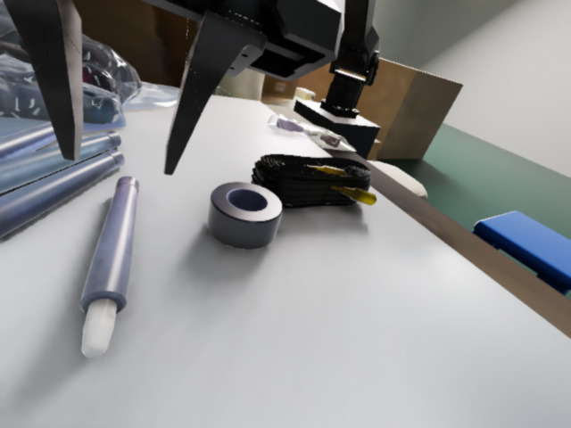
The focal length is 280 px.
Input: Tell me which of the small clear bag at (301, 131) and the yellow tipped cable at (284, 174) sits nearer to the lens.
Output: yellow tipped cable
Input: Could you estimate how far the surface at (328, 21) is from the camera? (Unit: inches) Roughly is fine. Leave out the unit.
Output: 5
Input: what is distance of the blue-purple cylinder at (106, 295) to the camera
(Unit: inches) Roughly is fine. Leave out the unit.
Output: 5
Input: Give me the range from the camera to the surface at (231, 223). (Unit: inches) Roughly is fine. Leave out the unit.
Output: 7
Input: How far away does the clear plastic bag at (164, 94) sit from the point where this was shot? (Unit: inches) Roughly is fine. Leave out the unit.
Output: 15
